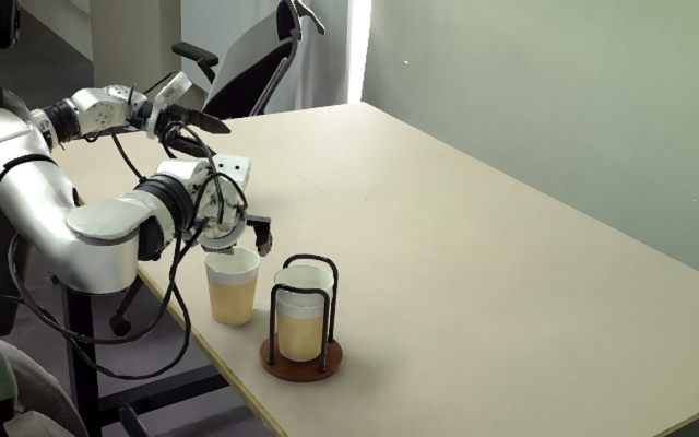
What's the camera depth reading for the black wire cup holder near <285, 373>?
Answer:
It's roughly 99 centimetres from the lens.
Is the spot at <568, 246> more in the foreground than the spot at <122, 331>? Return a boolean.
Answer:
true
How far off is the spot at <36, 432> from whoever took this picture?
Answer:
The spot at <36, 432> sits about 99 centimetres away.
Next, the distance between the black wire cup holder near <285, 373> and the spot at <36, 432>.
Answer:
Just about 31 centimetres.
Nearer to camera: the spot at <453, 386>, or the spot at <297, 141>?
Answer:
The spot at <453, 386> is nearer.
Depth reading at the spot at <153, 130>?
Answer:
The camera is 133 centimetres from the spot at <153, 130>.
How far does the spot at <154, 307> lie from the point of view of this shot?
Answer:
That's 254 centimetres.
